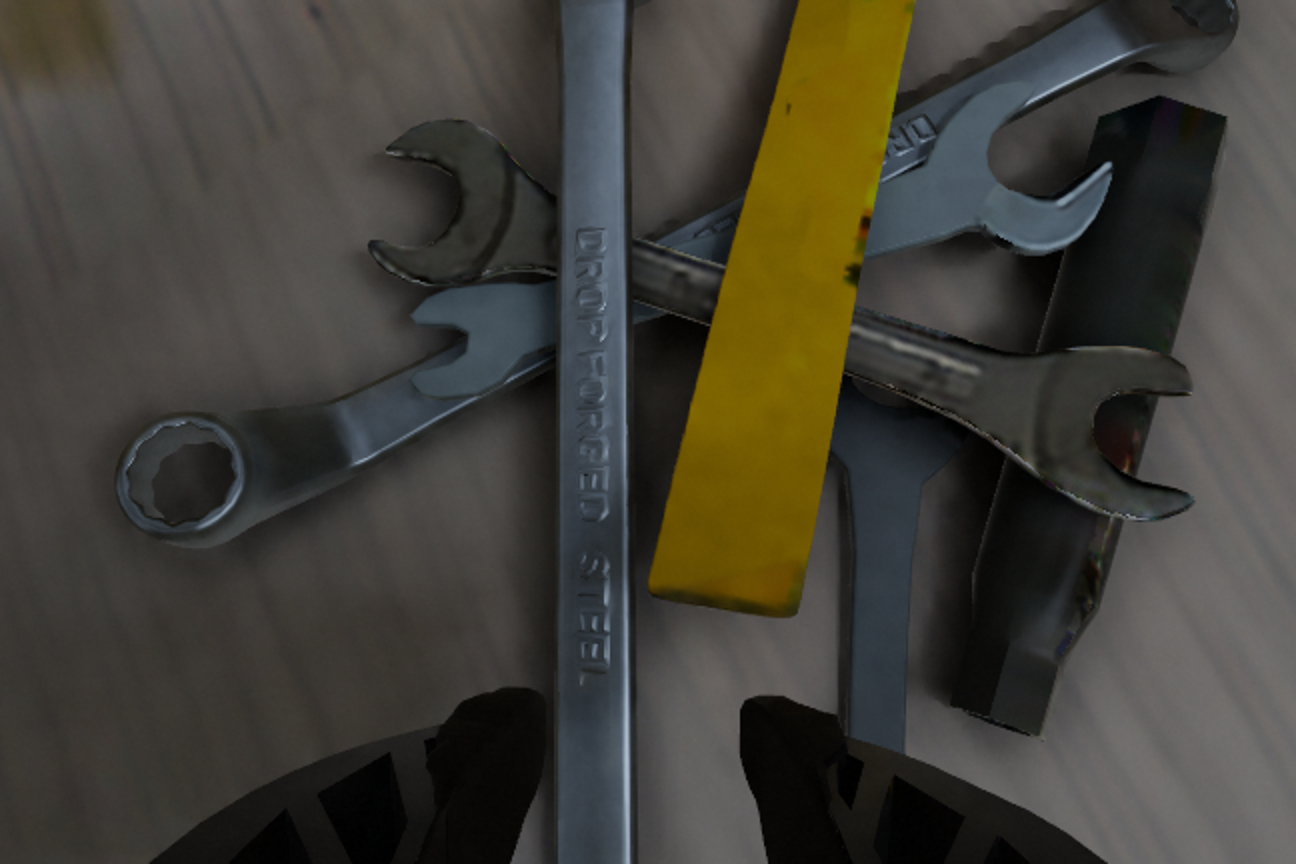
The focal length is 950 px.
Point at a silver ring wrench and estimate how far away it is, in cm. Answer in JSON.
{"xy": [603, 757], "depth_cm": 16.2}
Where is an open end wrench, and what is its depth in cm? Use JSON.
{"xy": [955, 209], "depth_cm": 17.8}
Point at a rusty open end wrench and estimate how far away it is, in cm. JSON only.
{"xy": [1015, 413], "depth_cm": 16.0}
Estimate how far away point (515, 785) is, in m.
0.10
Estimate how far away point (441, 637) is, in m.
0.18
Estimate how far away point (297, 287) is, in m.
0.20
